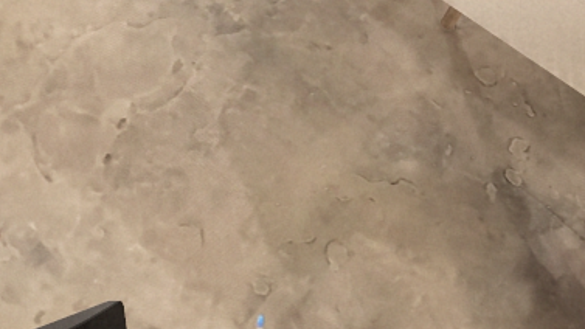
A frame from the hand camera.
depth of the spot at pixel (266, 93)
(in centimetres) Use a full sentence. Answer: The distance from the camera to the spot at pixel (266, 93) is 130.5 cm.
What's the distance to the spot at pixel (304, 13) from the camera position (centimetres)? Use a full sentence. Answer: From where the picture was taken, the spot at pixel (304, 13) is about 137.5 cm away.
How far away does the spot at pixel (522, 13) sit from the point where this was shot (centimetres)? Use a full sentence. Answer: The spot at pixel (522, 13) appears at a camera distance of 42.1 cm.
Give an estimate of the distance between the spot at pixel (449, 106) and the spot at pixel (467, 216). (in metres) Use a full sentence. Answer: From the spot at pixel (449, 106) to the spot at pixel (467, 216) it is 0.255 m.
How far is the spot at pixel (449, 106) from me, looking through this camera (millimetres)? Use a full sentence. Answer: The distance from the camera to the spot at pixel (449, 106) is 1278 mm.
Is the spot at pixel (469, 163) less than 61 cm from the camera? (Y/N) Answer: N
